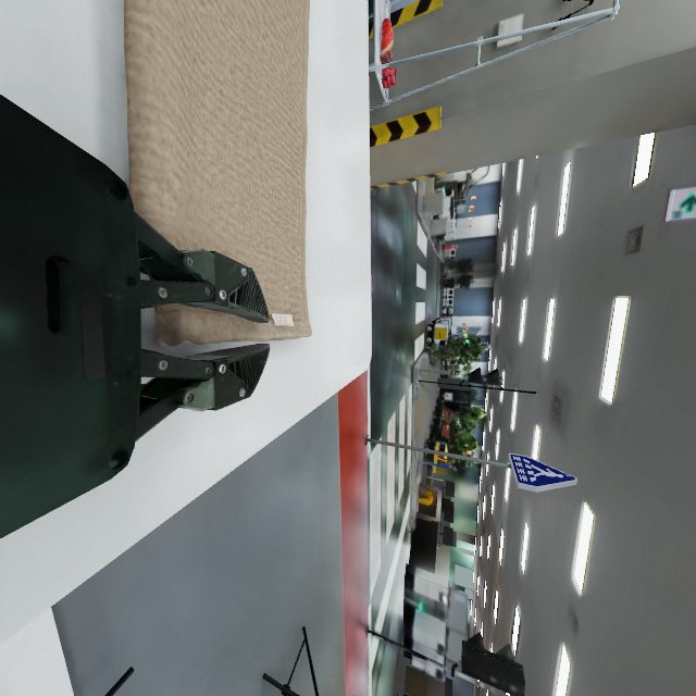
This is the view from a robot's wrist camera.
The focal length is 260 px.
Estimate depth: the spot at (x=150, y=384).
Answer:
Approx. 100mm
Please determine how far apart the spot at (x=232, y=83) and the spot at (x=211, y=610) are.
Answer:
Approx. 1742mm
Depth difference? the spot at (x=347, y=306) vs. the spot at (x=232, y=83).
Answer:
Approx. 228mm
